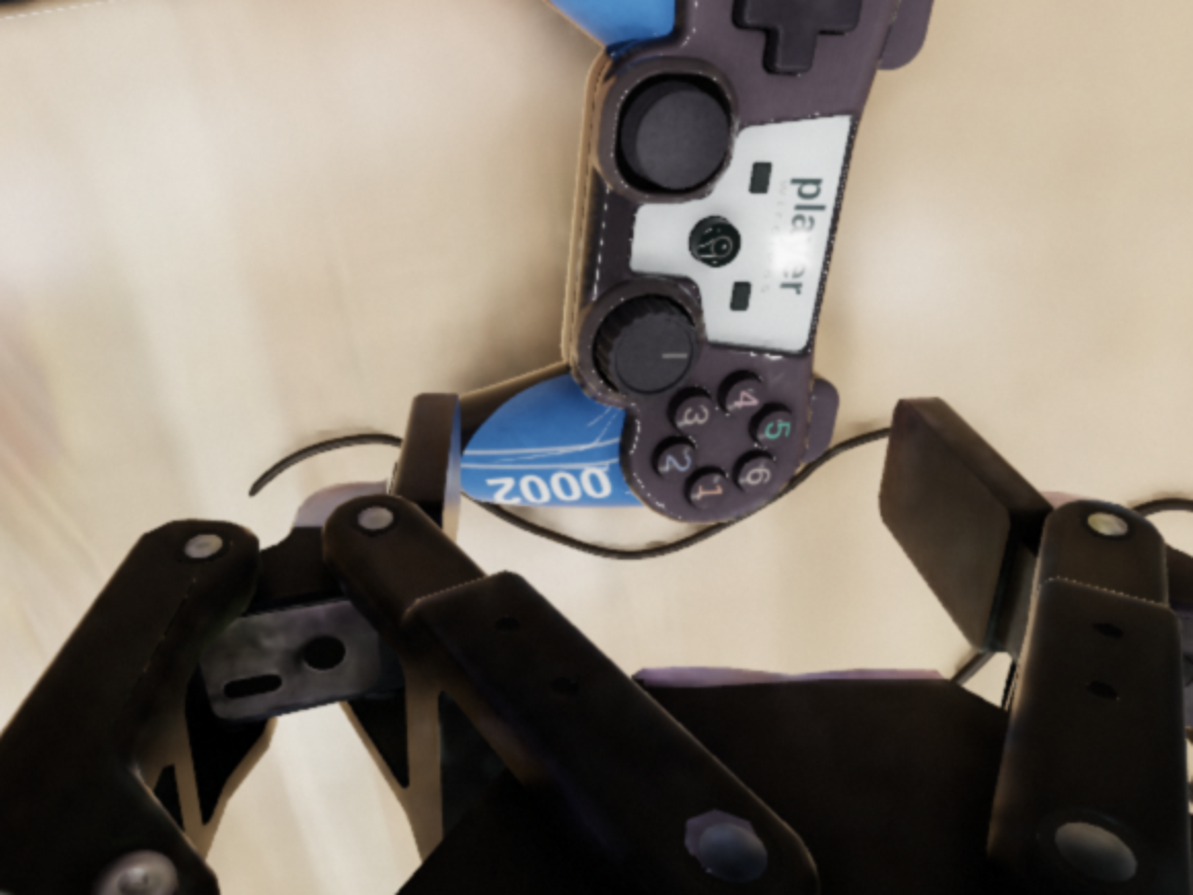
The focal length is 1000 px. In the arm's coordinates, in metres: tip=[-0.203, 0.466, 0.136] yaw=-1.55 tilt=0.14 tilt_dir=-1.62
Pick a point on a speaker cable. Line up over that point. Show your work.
Speaker cable: at (885, 435)
Spot straight below the gripper: (608, 336)
Error right in the picture ≈ 0.095 m
Error up in the picture ≈ -0.053 m
Picture right, in the arm's axes = (cos(yaw), sin(yaw)) = (cos(-1.55), sin(-1.55)) = (0.021, -1.000)
Picture up, in the arm's axes = (-sin(yaw), cos(yaw)) = (1.000, 0.021)
Move = error right × picture right + error up × picture up = 0.095 × (0.021, -1.000) + (-0.053) × (1.000, 0.021) = (-0.051, -0.096) m
Goal = tip + move = (-0.203, 0.466) + (-0.051, -0.096) = (-0.254, 0.370) m
Distance to move = √((-0.051)² + (-0.096)²) = 0.109 m
Lined up already (within 0.02 m)? 0.109 ≥ 0.02, so no
